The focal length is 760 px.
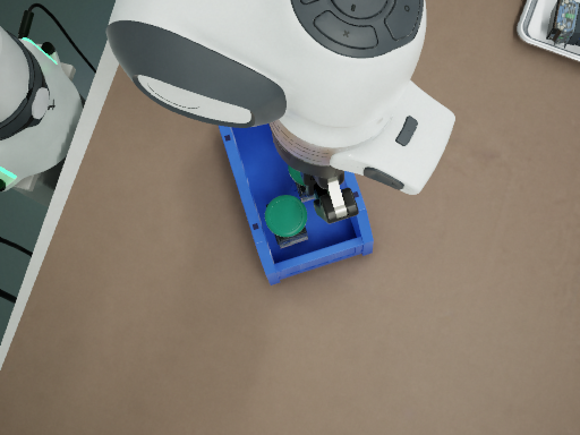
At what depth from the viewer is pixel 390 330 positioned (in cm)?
77.3

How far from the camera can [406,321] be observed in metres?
0.774

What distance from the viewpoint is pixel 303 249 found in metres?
0.785

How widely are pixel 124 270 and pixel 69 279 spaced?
0.188 feet

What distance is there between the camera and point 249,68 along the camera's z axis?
0.412m

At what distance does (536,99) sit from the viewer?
0.808 metres

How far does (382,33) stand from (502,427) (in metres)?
0.509

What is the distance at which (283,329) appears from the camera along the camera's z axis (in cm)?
77.7

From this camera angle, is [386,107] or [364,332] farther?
[364,332]

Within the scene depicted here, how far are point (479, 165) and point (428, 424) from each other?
0.885ft

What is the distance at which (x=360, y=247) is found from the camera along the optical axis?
2.473ft

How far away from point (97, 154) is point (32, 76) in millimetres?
103

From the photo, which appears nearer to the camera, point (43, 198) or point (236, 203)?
point (236, 203)

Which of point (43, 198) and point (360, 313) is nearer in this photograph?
point (360, 313)

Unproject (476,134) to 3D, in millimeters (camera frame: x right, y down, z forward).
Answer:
(197, -88, 804)

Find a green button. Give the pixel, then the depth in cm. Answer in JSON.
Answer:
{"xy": [291, 218], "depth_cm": 71.0}

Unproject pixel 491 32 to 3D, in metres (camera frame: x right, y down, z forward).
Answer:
(0.217, -0.200, 0.821)

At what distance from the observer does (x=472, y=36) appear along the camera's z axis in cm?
82.1
